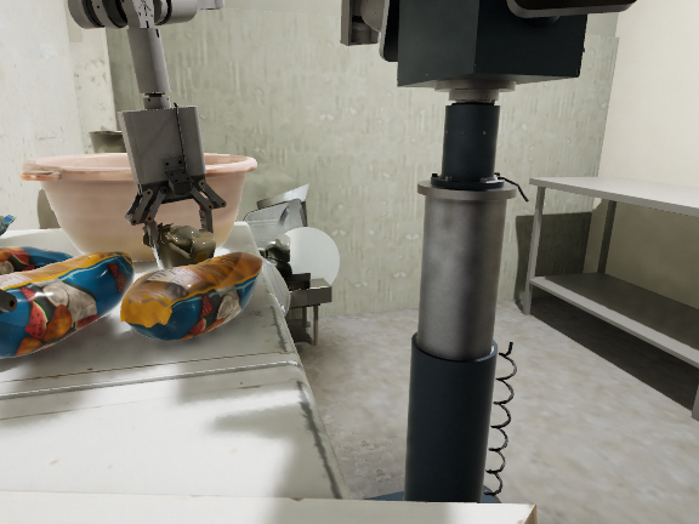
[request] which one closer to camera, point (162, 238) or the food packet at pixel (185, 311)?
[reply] The food packet at pixel (185, 311)
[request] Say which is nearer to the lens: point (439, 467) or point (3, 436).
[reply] Point (3, 436)
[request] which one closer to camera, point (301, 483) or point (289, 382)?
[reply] Point (301, 483)
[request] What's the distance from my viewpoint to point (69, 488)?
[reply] Approximately 327 mm
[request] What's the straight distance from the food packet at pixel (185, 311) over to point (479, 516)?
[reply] Approximately 359 mm
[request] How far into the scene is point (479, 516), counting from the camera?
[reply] Approximately 282 mm
